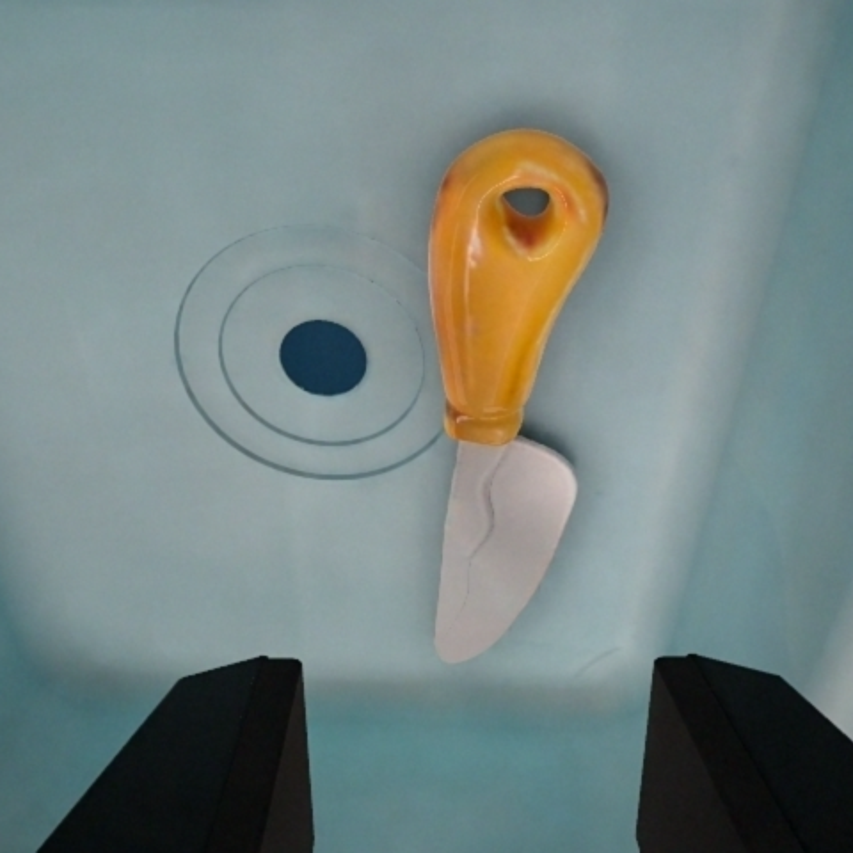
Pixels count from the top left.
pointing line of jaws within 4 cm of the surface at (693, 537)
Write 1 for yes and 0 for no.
0
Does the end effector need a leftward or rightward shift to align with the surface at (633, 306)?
right
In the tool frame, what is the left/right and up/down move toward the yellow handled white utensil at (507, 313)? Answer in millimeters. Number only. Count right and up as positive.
8, 35
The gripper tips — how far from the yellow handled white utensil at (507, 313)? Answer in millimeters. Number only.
78
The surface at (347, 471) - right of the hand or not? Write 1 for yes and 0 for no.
0
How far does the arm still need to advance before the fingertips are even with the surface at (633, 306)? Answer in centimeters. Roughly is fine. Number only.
8
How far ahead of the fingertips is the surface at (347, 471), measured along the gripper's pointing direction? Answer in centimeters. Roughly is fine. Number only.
10
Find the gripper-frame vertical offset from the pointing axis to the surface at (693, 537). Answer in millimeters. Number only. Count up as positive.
-18
